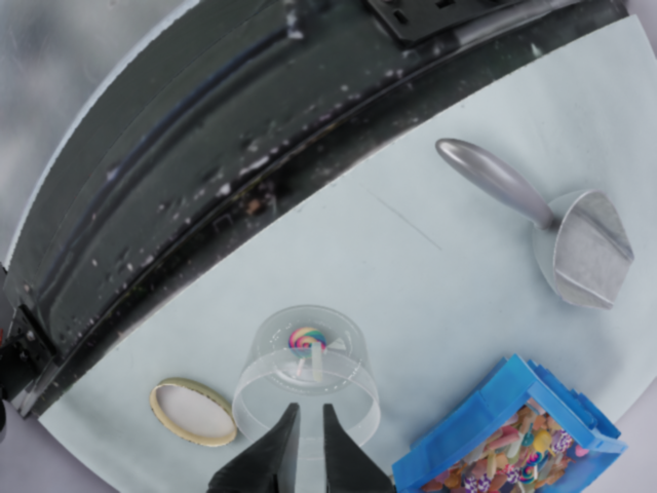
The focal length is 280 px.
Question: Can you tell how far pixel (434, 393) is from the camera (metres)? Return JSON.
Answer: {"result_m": 0.210}

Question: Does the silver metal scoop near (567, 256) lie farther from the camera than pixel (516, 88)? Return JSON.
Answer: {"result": true}

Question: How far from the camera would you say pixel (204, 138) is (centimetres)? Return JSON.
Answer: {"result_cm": 14.9}

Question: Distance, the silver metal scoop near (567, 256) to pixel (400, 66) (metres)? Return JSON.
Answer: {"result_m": 0.187}

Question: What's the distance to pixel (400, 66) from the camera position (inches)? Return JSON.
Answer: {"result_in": 5.5}

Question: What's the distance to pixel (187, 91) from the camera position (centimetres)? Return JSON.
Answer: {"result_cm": 14.0}

